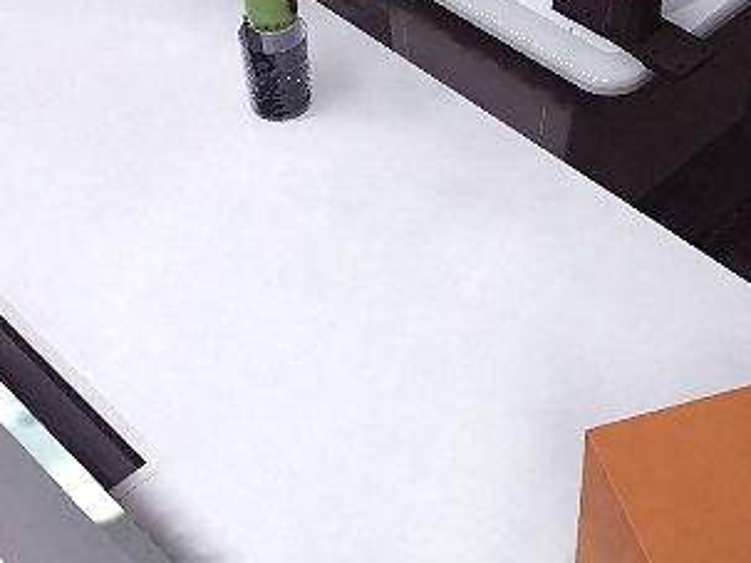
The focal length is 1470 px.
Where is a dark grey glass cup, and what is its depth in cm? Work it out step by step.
Location: (278, 83)
Edges: (242, 68), (311, 68)
Apparent size = 311 − 242 = 69 px
True size ≈ 7.6 cm
Distance from the camera = focal length × true size / apparent size = 1470 × 7.6 / 69 = 161.9 cm
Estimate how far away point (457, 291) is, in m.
1.46
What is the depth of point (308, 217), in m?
1.54
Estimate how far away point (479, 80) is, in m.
2.10
